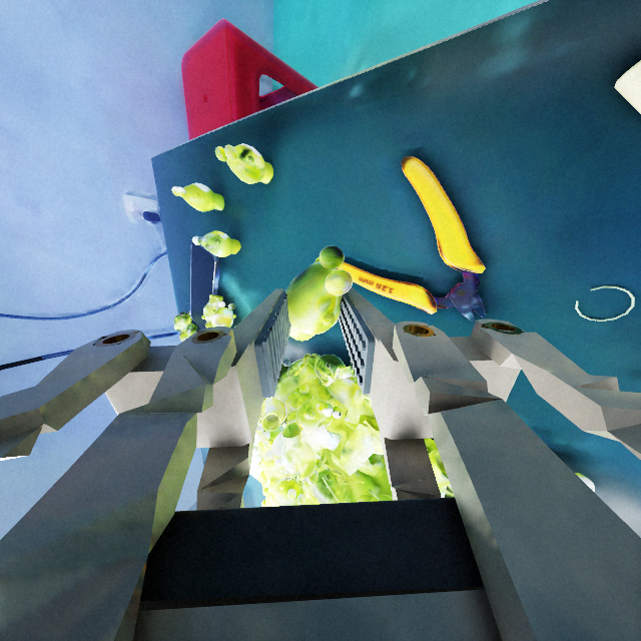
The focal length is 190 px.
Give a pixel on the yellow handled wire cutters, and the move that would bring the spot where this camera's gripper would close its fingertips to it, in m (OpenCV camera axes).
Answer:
(454, 236), offset (0.097, -0.052, 0.034)

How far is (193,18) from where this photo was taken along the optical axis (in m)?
0.70

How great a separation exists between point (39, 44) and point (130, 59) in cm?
20.7

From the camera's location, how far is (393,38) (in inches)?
26.97

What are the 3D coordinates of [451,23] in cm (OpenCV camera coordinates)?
(40.5, -92.0, 60.1)

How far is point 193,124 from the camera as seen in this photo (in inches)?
26.92

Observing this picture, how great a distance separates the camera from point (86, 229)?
0.64 metres

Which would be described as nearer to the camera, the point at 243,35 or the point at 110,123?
the point at 243,35

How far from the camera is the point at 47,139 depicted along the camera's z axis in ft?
1.78

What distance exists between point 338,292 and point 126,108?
3.597ft

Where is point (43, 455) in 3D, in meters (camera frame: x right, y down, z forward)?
(-1.017, 0.495, 0.712)

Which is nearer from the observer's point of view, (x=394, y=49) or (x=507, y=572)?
(x=507, y=572)

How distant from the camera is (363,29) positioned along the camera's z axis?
72.7cm

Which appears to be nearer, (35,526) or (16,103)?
(35,526)

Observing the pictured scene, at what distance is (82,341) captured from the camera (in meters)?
0.71

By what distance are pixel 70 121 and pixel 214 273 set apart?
782 mm

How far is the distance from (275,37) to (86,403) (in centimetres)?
163.1

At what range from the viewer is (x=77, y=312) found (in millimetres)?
679
